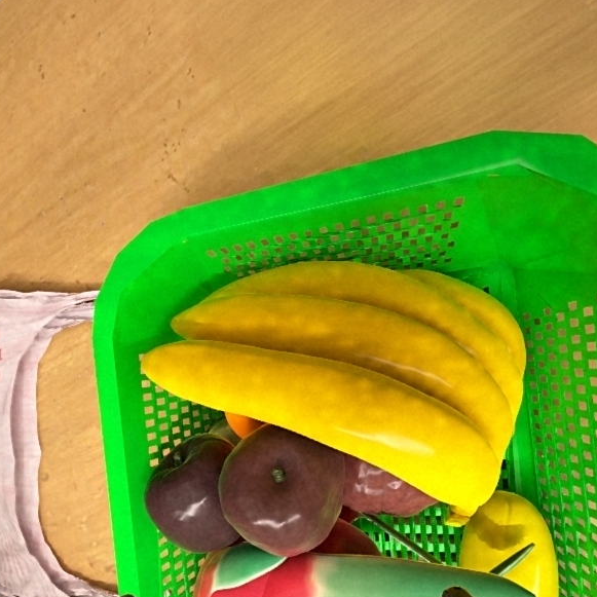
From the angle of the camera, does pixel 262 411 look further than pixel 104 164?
No

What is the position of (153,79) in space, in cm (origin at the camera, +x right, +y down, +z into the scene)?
(-11.9, -16.5, 35.6)

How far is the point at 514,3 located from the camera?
29.5 centimetres

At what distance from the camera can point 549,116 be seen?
0.917 feet

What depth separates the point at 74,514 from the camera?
31.7 cm

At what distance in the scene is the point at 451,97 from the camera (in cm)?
29.5

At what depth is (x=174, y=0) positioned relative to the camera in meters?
0.360

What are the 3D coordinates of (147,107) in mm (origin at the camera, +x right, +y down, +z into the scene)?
(-125, -144, 354)

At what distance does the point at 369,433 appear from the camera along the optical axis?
0.477 ft

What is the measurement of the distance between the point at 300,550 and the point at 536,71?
30.4cm

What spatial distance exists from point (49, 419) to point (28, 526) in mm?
104

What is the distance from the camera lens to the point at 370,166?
0.637ft

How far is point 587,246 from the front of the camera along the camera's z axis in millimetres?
190

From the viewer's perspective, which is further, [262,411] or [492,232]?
[492,232]

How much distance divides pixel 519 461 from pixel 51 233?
405mm

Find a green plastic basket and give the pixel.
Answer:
(548, 204)

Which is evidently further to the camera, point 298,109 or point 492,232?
point 298,109

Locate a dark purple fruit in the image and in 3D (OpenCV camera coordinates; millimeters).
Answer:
(292, 472), at (-3, 77, 163)

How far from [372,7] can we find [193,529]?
13.62 inches
